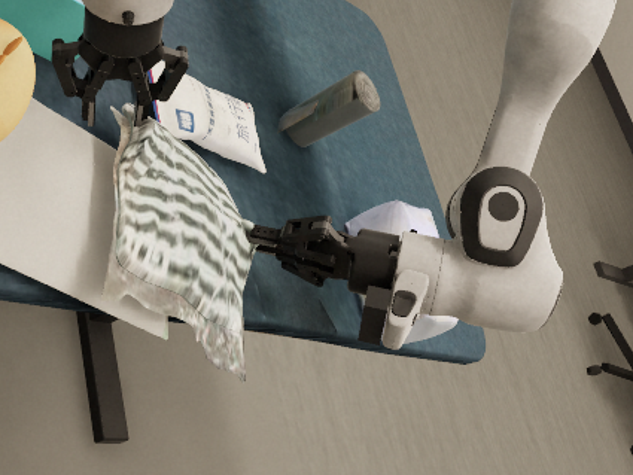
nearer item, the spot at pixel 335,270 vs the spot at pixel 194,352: The spot at pixel 335,270
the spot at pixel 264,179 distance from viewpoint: 1.331 metres
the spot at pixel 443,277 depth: 1.097 metres
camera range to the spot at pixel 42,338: 1.892 metres
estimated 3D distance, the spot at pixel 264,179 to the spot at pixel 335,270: 0.229 metres
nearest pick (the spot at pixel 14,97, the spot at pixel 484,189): The spot at pixel 14,97
